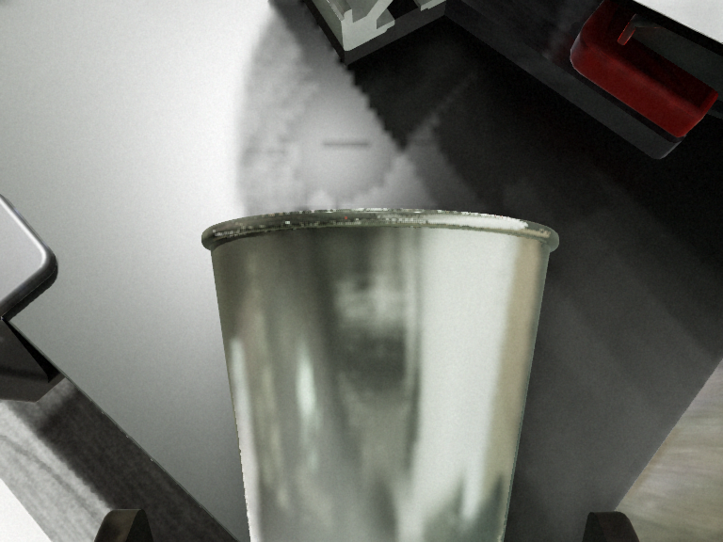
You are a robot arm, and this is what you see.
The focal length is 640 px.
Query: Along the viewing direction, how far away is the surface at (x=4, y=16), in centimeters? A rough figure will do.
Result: The depth is 18 cm.
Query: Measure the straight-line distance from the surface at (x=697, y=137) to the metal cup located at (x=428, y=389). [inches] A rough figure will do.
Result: Looks like 5 in.
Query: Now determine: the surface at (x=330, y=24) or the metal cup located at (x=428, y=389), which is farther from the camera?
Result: It would be the surface at (x=330, y=24).
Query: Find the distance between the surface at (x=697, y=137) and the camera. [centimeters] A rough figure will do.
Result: I'd say 17 cm.
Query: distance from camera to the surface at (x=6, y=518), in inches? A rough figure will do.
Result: The depth is 39 in.
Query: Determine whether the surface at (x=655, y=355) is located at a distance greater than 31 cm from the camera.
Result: no
